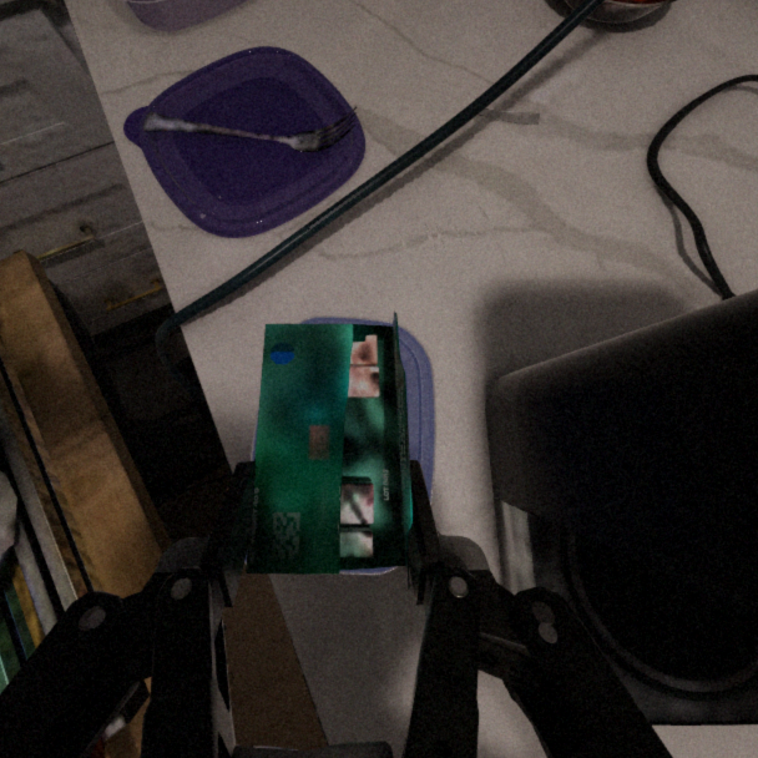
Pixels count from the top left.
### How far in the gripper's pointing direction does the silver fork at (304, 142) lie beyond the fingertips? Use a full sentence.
For the fingertips to be even with the silver fork, the arm must advance 9.3 inches.

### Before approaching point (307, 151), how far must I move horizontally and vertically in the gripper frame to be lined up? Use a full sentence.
The sideways and vertical offset from the gripper's axis to point (307, 151) is 1.1 inches to the left and 4.4 inches up.

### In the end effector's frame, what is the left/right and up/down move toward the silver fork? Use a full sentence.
The gripper is lined up with the silver fork once it moves 1.2 inches to the left and 4.6 inches up.

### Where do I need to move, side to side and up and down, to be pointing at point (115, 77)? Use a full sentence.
The gripper is lined up with point (115, 77) once it moves 8.2 inches to the left and 6.8 inches up.

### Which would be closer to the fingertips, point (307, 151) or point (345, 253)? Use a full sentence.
Weighing point (307, 151) against point (345, 253), the one closer to the hand is point (345, 253).

